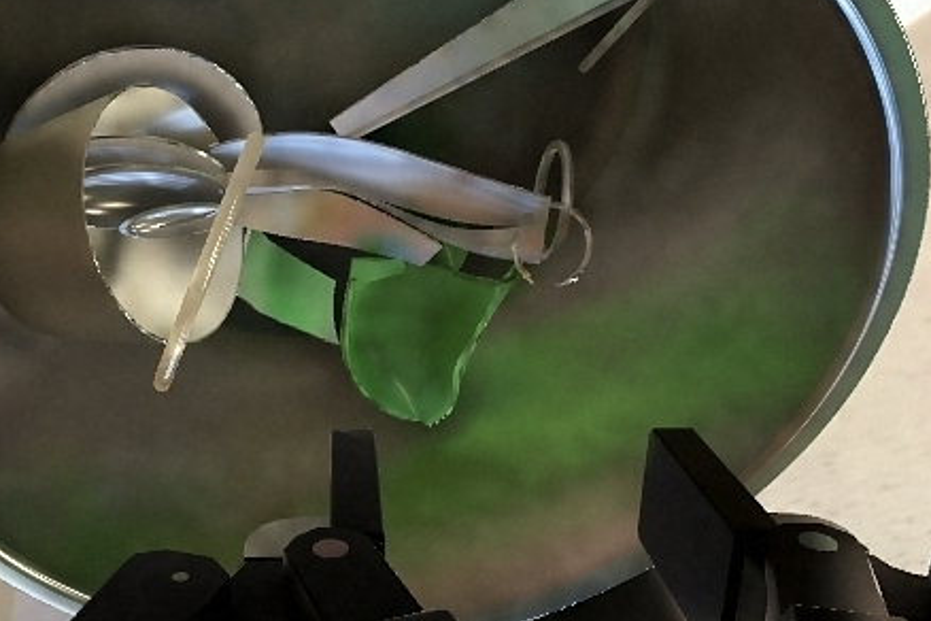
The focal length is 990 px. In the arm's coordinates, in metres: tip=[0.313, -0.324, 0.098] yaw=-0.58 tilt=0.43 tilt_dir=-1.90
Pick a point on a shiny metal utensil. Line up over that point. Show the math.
Shiny metal utensil: pixel (417, 181)
Spot straight below the gripper: (427, 231)
Gap right in the image ≈ -0.002 m
Gap up in the image ≈ 0.010 m
Image right, in the arm's axes = (cos(yaw), sin(yaw)) = (cos(-0.58), sin(-0.58)) = (0.836, -0.548)
Image up, in the arm's axes = (-sin(yaw), cos(yaw)) = (0.548, 0.836)
Move = gap right × image right + gap up × image up = -0.002 × (0.836, -0.548) + 0.010 × (0.548, 0.836) = (0.004, 0.009) m
Target = tip + move = (0.313, -0.324) + (0.004, 0.009) = (0.317, -0.315) m
Distance to move = √(0.004² + 0.009²) = 0.010 m
Lined up already (within 0.02 m)? 0.010 < 0.02, so yes
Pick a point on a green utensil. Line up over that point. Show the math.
Green utensil: pixel (432, 324)
Spot straight below the gripper: (427, 231)
Gap right in the image ≈ 0.004 m
Gap up in the image ≈ -0.027 m
Image right, in the arm's axes = (cos(yaw), sin(yaw)) = (cos(-0.58), sin(-0.58)) = (0.836, -0.548)
Image up, in the arm's axes = (-sin(yaw), cos(yaw)) = (0.548, 0.836)
Move = gap right × image right + gap up × image up = 0.004 × (0.836, -0.548) + (-0.027) × (0.548, 0.836) = (-0.011, -0.025) m
Target = tip + move = (0.313, -0.324) + (-0.011, -0.025) = (0.302, -0.349) m
Distance to move = √((-0.011)² + (-0.025)²) = 0.027 m
Lined up already (within 0.02 m)? 0.027 ≥ 0.02, so no
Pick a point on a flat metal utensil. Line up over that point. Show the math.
Flat metal utensil: pixel (506, 28)
Spot straight below the gripper: (427, 231)
Gap right in the image ≈ 0.014 m
Gap up in the image ≈ 0.045 m
Image right, in the arm's axes = (cos(yaw), sin(yaw)) = (cos(-0.58), sin(-0.58)) = (0.836, -0.548)
Image up, in the arm's axes = (-sin(yaw), cos(yaw)) = (0.548, 0.836)
Move = gap right × image right + gap up × image up = 0.014 × (0.836, -0.548) + 0.045 × (0.548, 0.836) = (0.036, 0.030) m
Target = tip + move = (0.313, -0.324) + (0.036, 0.030) = (0.349, -0.294) m
Distance to move = √(0.036² + 0.030²) = 0.047 m
Lined up already (within 0.02 m)? 0.047 ≥ 0.02, so no
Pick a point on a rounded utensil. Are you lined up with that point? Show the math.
Rounded utensil: pixel (37, 190)
Spot straight below the gripper: (427, 231)
Gap right in the image ≈ -0.079 m
Gap up in the image ≈ 0.025 m
Image right, in the arm's axes = (cos(yaw), sin(yaw)) = (cos(-0.58), sin(-0.58)) = (0.836, -0.548)
Image up, in the arm's axes = (-sin(yaw), cos(yaw)) = (0.548, 0.836)
Move = gap right × image right + gap up × image up = -0.079 × (0.836, -0.548) + 0.025 × (0.548, 0.836) = (-0.052, 0.064) m
Target = tip + move = (0.313, -0.324) + (-0.052, 0.064) = (0.261, -0.260) m
Distance to move = √((-0.052)² + 0.064²) = 0.082 m
Lined up (within 0.02 m)? 0.082 ≥ 0.02, so no
